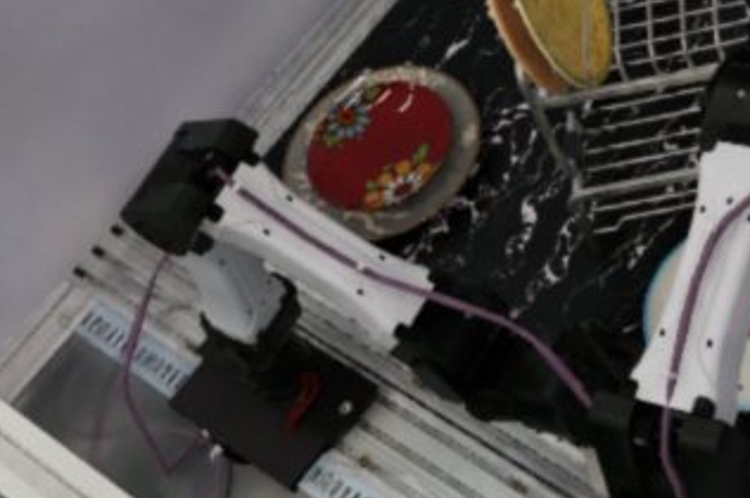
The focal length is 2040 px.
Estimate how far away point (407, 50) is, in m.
2.17
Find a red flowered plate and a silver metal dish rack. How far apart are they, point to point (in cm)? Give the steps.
Red flowered plate: at (359, 176), depth ≈ 208.0 cm
Silver metal dish rack: at (575, 157), depth ≈ 191.7 cm
Offset in the image plane ≈ 21.4 cm
Depth offset = 208.0 - 191.7 = 16.3 cm
Total distance = √(offset in the image plane² + depth offset²) = √(21.4² + 16.3²) = 26.9 cm
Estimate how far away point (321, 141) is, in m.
2.11
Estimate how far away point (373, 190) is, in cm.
206.3
